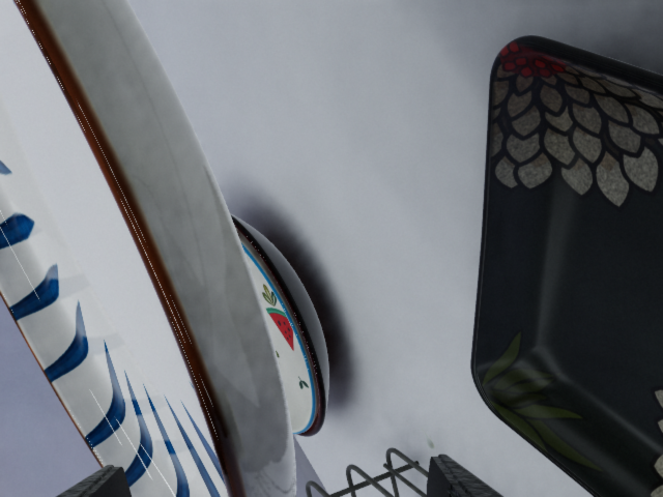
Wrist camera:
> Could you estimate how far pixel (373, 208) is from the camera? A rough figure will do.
About 18 in.
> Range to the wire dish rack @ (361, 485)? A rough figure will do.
About 21 in.
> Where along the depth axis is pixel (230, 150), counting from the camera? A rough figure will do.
About 24 in.
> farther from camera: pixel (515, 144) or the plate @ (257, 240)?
The plate @ (257, 240).
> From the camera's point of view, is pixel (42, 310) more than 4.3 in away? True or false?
True.
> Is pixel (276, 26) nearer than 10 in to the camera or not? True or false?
False.
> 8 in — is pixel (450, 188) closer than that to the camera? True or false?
False.
